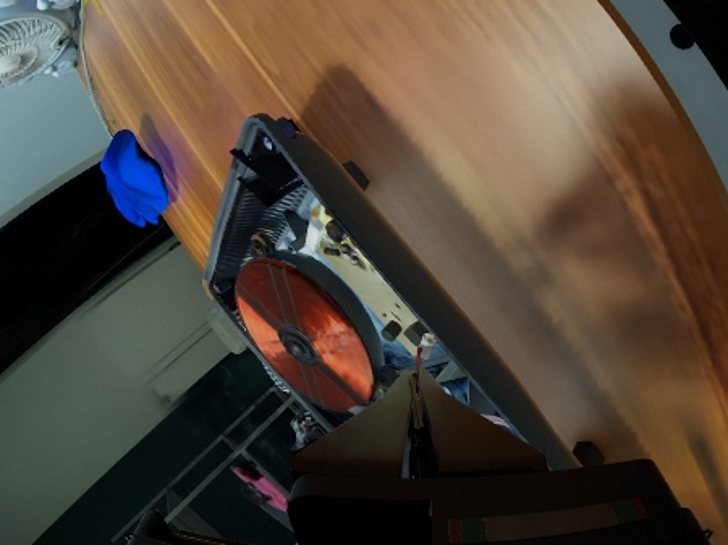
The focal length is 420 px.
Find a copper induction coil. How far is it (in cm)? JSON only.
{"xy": [319, 311], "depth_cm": 27.1}
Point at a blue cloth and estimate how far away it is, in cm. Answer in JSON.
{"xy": [135, 165], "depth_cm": 38.5}
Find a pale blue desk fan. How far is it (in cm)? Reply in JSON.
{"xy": [0, 54], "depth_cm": 29.5}
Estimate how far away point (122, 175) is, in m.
0.391
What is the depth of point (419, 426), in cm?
8.8
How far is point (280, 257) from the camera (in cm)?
26.8
